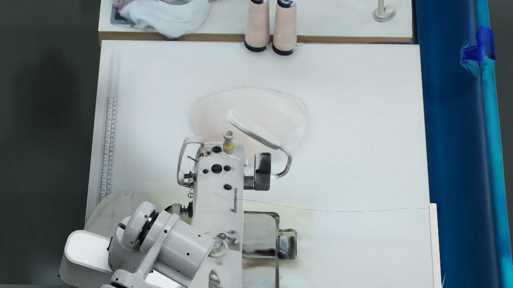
How big is the white cloth at pixel [188, 17] along its longest side? Use feet. roughly 0.5 ft
Please report the distance between the lens and the white cloth at pixel [188, 17]. Use feet. roughly 11.4 ft
